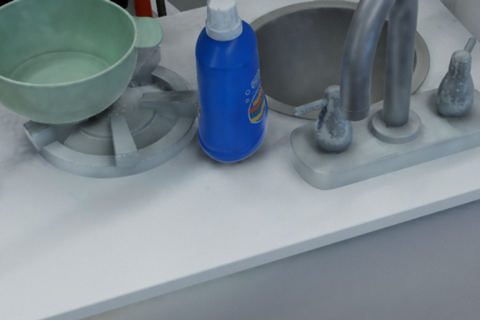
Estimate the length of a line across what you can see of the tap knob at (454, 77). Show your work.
True size ≈ 5.0 cm
Edges: (453, 117), (456, 50)
Size in the image = √((456 − 453)² + (117 − 50)²) = 67 px
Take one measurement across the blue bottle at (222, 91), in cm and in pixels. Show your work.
True size ≈ 4.8 cm
Edges: (198, 92), (262, 90)
Size in the image = √((262 − 198)² + (92 − 90)²) = 64 px
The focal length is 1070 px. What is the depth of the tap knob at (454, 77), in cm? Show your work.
Distance = focal length × true size / size in the image = 1070 × 5.0 / 67 = 79.9 cm
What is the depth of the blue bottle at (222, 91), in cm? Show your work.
Distance = focal length × true size / size in the image = 1070 × 4.8 / 64 = 80.2 cm
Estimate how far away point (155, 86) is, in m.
0.866
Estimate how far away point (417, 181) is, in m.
0.777
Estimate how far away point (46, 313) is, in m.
0.701
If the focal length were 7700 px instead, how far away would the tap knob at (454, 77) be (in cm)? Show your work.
Distance = focal length × true size / size in the image = 7700 × 5.0 / 67 = 574.6 cm
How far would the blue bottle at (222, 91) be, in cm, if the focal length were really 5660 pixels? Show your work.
Distance = focal length × true size / size in the image = 5660 × 4.8 / 64 = 424.5 cm
